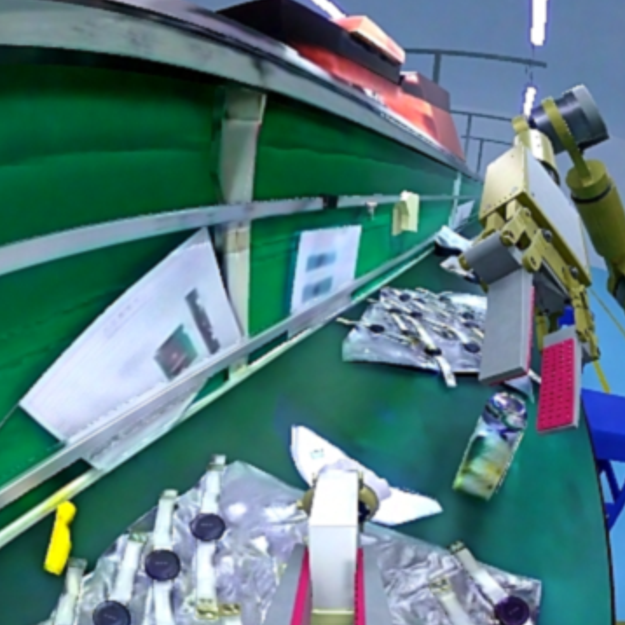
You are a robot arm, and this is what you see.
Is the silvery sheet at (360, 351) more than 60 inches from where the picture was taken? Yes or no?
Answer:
no
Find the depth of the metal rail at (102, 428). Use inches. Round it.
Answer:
14
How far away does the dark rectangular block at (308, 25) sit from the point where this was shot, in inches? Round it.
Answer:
19
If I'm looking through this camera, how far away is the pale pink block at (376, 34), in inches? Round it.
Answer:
25
